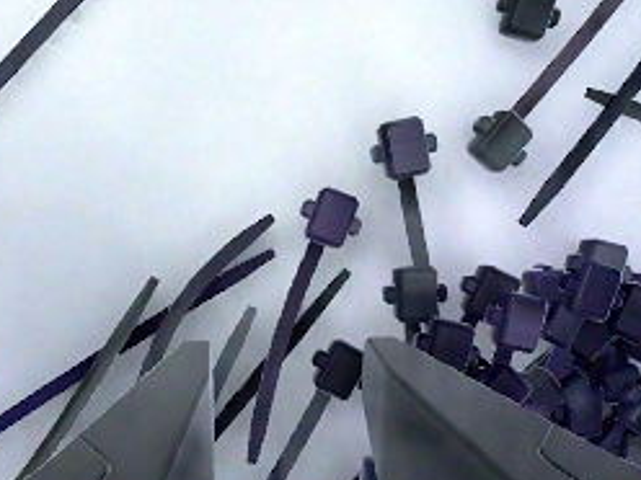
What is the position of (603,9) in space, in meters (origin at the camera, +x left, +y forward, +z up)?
(-0.049, 0.141, 0.040)

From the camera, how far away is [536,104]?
14.0 centimetres

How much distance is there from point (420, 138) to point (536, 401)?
0.05 meters

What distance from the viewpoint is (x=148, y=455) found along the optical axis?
69 millimetres

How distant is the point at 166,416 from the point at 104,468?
0.01 meters

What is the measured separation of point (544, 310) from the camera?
0.427 feet

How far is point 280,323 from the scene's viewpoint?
134 mm

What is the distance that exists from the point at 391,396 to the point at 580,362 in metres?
0.06

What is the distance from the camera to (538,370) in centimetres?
13.7

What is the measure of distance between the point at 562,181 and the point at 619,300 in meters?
0.02

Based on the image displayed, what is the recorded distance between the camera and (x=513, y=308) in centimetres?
12.9

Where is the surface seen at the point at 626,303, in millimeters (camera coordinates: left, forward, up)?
(-52, 136, -11)

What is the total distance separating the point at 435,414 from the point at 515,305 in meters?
0.05

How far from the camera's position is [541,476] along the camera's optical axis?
6.7 centimetres

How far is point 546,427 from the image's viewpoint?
0.08 metres

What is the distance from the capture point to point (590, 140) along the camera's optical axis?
140mm

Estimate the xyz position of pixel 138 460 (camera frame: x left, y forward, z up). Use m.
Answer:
(0.017, 0.068, -0.020)
